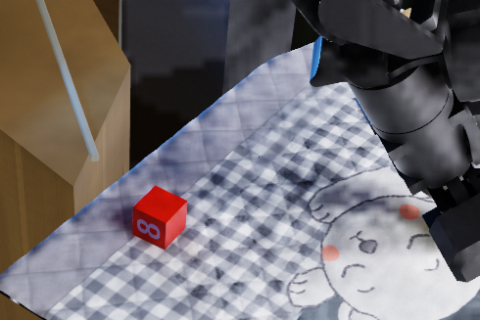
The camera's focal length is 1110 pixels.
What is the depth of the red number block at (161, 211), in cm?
80.2
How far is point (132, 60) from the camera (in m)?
1.265
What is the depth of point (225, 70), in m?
1.198
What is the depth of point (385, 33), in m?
0.642
